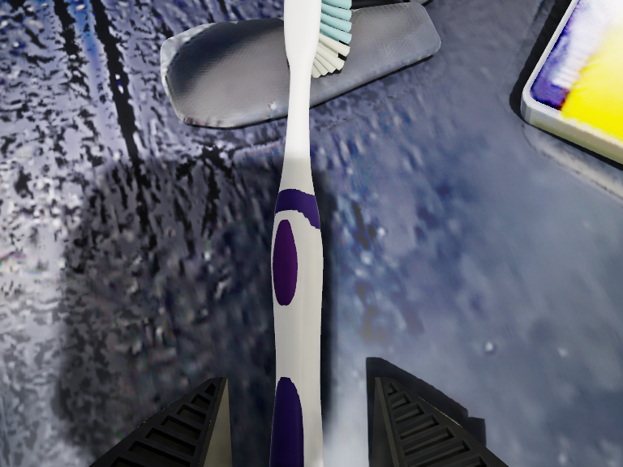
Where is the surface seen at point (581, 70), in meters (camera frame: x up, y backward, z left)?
(0.048, -0.166, -0.079)

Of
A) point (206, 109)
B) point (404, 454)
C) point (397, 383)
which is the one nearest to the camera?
point (404, 454)

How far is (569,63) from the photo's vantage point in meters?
0.167

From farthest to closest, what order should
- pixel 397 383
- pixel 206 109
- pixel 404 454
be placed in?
pixel 206 109, pixel 397 383, pixel 404 454

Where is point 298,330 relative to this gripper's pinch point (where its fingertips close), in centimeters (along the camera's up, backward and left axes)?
(2.3, -0.1, 0.1)

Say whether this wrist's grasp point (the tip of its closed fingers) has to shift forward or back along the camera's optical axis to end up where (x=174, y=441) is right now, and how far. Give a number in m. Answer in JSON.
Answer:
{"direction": "back", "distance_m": 0.025}

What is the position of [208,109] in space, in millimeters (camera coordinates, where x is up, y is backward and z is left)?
(38, -174, 32)

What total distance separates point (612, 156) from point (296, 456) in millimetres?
127

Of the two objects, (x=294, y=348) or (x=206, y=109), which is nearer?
(x=294, y=348)

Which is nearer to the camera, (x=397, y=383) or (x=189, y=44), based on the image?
(x=397, y=383)

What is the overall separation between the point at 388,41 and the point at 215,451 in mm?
130

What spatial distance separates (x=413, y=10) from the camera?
18.3 cm

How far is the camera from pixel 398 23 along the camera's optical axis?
0.594ft

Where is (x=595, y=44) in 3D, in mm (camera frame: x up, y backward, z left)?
(56, -165, -83)

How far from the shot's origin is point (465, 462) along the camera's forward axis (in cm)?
11.2

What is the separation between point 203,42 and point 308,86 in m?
0.044

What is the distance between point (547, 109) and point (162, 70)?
11.9 cm

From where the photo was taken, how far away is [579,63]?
16.6 centimetres

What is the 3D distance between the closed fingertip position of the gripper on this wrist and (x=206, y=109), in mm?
96

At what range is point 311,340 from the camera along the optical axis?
0.478ft

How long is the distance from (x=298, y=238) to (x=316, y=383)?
0.038 metres

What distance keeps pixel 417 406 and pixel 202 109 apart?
107mm

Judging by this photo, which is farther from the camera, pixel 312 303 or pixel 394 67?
pixel 394 67

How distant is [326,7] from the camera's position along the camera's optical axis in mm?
164

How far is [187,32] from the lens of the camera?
0.182m

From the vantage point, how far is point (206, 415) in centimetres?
12.5

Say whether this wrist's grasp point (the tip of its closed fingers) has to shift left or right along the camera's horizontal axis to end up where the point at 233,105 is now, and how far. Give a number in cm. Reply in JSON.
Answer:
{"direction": "left", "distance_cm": 2.2}
